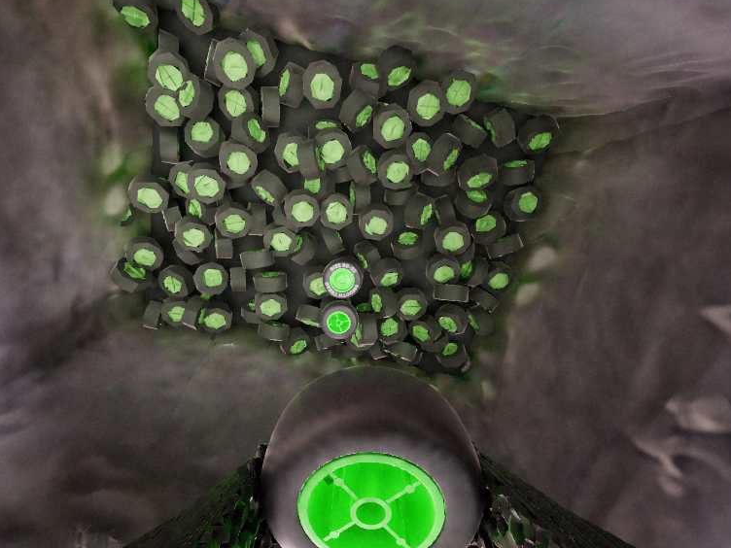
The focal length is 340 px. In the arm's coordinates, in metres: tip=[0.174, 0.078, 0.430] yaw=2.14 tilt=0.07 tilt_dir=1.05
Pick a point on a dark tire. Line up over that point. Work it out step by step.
Dark tire: at (339, 305)
Going straight down, the gripper lands at: (347, 227)
Gap right in the picture ≈ -0.014 m
Gap up in the picture ≈ -0.083 m
Picture right, in the arm's axes = (cos(yaw), sin(yaw)) = (cos(2.14), sin(2.14)) = (-0.539, 0.842)
Picture up, in the arm's axes = (-sin(yaw), cos(yaw)) = (-0.842, -0.539)
Move = gap right × picture right + gap up × picture up = -0.014 × (-0.539, 0.842) + (-0.083) × (-0.842, -0.539) = (0.077, 0.033) m
New position = tip + move = (0.174, 0.078) + (0.077, 0.033) = (0.251, 0.111) m
Length of the move = √(0.077² + 0.033²) = 0.084 m
Lined up before moving (within 0.02 m)? 0.084 ≥ 0.02, so no
